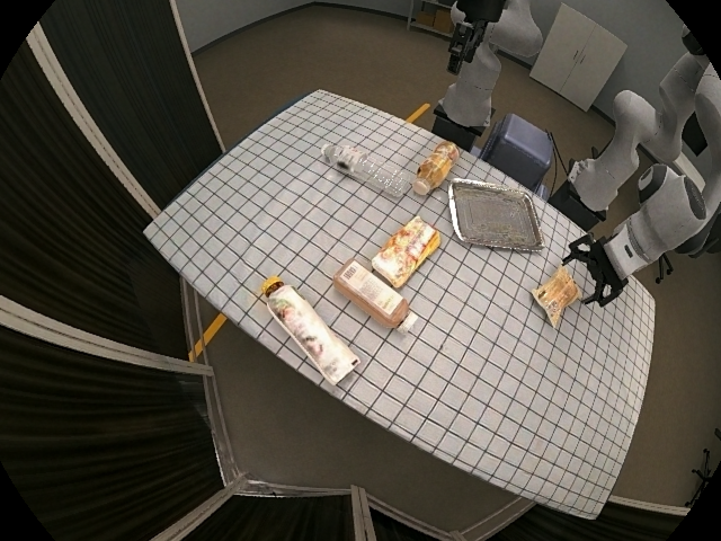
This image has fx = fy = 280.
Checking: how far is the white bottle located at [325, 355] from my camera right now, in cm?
Approx. 41.9 centimeters.
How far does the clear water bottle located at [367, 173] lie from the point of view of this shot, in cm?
Approx. 59.3 centimeters.
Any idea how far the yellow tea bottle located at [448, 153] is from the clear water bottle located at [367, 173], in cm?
Approx. 21.1 centimeters.
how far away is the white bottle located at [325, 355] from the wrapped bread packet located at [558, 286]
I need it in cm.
Approx. 52.0 centimeters.
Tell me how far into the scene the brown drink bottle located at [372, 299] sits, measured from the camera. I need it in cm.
Approx. 46.8 centimeters.
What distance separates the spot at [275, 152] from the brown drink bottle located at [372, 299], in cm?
Approx. 47.4 centimeters.
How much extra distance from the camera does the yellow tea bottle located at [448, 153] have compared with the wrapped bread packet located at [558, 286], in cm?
Approx. 9.3 centimeters.
